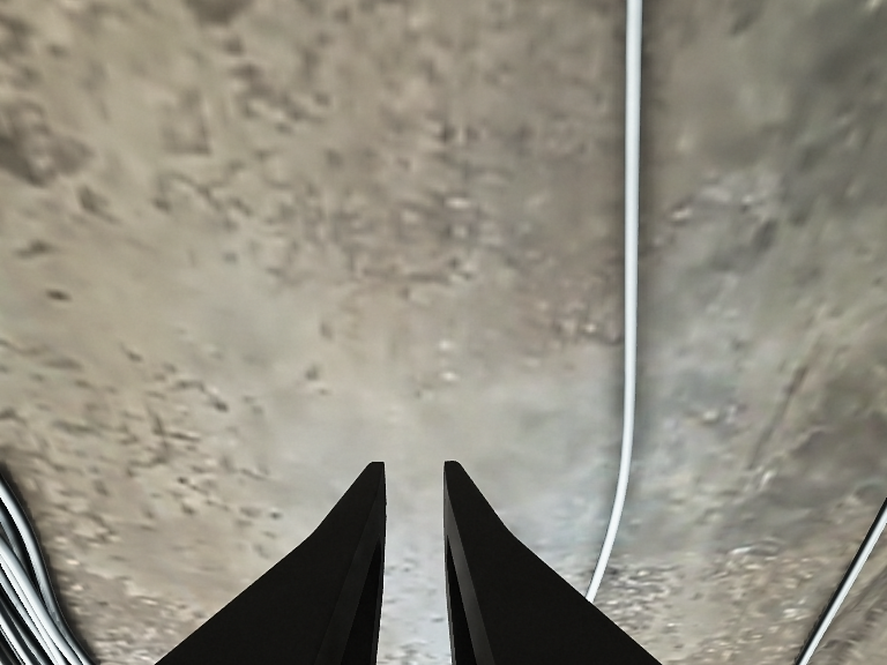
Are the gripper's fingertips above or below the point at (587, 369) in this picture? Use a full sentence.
In the picture, the gripper's fingertips are below the point at (587, 369).

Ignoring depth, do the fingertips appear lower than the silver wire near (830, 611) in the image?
No.

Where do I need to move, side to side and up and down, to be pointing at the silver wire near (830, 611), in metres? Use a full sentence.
The horizontal and vertical correction to target the silver wire near (830, 611) is 0.170m right and 0.120m down.

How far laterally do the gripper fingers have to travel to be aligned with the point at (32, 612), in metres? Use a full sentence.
The left-right offset of the point at (32, 612) with respect to the end effector is 0.152m left.

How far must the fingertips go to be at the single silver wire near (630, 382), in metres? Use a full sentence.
The single silver wire near (630, 382) lies roughly 0.076m from the fingertips.

